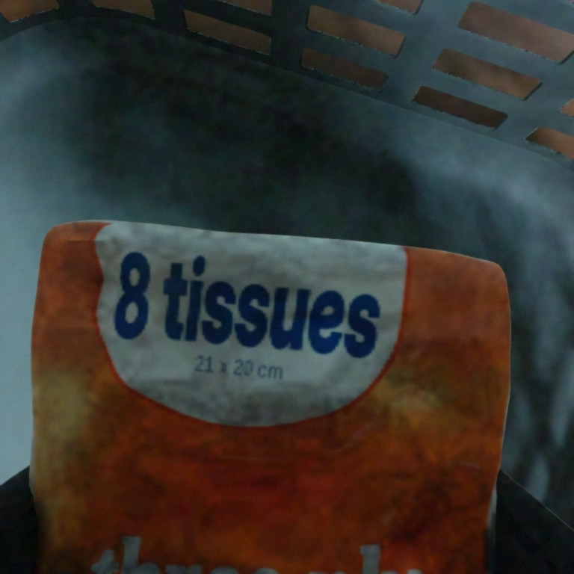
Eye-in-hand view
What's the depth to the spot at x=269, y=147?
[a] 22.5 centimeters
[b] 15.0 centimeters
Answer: a
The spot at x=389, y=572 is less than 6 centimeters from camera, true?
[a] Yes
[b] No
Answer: b
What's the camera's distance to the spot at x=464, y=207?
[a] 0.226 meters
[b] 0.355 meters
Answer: a
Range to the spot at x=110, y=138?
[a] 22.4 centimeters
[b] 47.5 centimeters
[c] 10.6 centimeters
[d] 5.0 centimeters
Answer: a
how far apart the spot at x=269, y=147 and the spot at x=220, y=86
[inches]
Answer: 1.0 inches.
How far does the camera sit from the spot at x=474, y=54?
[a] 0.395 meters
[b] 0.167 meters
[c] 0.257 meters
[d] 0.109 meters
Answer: b
